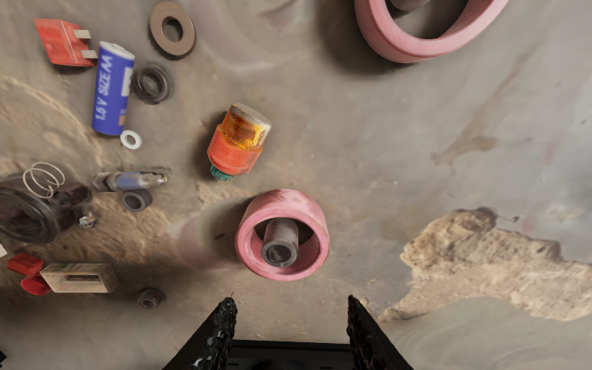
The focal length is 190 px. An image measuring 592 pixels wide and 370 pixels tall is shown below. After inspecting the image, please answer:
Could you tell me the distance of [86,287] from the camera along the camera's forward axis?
0.639 feet

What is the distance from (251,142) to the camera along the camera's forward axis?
115mm

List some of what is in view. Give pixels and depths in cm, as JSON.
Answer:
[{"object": "dark reddish-brown sleeve", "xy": [60, 197], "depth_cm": 15.2}, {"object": "pink hollow cylinder", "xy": [312, 247], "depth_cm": 16.1}, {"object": "blue battery", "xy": [109, 107], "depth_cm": 11.8}]

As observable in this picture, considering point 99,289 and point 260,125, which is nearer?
point 260,125

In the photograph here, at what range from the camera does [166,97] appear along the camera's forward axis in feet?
0.414

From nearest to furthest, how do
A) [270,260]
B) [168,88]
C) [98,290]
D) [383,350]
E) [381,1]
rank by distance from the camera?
[383,350]
[381,1]
[168,88]
[270,260]
[98,290]

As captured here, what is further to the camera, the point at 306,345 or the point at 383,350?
the point at 306,345

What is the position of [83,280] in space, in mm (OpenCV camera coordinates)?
(-214, 97, 196)

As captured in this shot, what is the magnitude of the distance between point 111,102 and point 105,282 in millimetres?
174

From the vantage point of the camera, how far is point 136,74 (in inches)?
4.65

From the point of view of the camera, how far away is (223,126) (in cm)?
11.4

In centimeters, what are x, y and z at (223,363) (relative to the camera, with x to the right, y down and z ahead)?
(-3.2, 7.8, 8.5)

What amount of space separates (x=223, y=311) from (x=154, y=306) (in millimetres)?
183

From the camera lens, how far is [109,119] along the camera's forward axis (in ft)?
0.398

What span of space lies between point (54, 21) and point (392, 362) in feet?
0.710

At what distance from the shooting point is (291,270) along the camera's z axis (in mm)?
157

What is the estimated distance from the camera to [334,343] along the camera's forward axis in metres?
0.245

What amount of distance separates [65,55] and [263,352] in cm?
30.9
